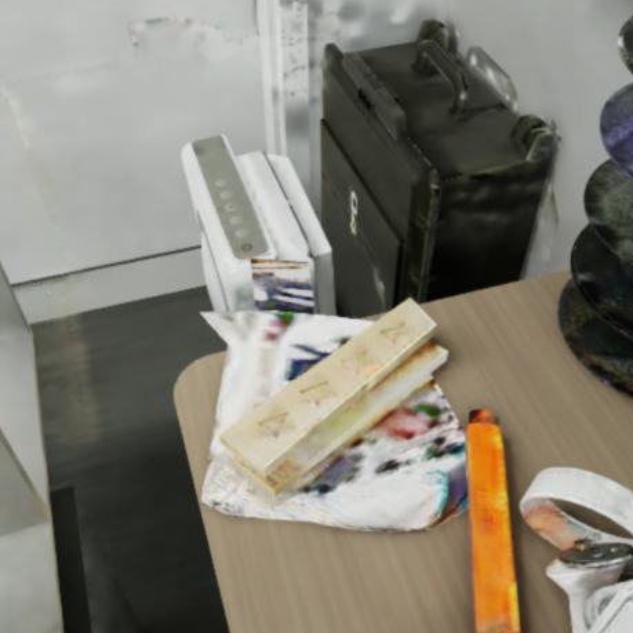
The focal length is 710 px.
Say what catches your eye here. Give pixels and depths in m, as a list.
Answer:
- crumpled white sheet (385, 461): 0.582 m
- white ring (578, 570): 0.478 m
- wooden block (320, 396): 0.576 m
- filament spool (621, 225): 0.574 m

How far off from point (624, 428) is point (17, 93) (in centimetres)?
129.3

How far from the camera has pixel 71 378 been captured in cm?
154.8

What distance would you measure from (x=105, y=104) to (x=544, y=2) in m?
0.886

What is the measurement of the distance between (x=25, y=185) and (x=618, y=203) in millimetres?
1332

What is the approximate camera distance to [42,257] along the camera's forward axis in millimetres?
1713

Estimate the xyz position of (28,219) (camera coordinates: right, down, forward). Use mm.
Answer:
(-663, -222, 1627)

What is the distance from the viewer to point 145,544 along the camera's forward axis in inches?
50.84

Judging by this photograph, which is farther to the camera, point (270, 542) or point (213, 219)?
point (213, 219)

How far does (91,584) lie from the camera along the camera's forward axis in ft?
2.627

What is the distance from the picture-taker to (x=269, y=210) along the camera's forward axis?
1275 mm

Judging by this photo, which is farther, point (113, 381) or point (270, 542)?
point (113, 381)

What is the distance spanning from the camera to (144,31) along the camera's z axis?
4.569ft

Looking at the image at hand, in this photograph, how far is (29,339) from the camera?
3.212ft

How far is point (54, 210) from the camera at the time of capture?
64.13 inches

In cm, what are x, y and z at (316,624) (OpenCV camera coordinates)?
(0.0, 21.3, 49.7)

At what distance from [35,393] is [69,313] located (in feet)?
2.619

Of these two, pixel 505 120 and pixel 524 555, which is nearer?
pixel 524 555
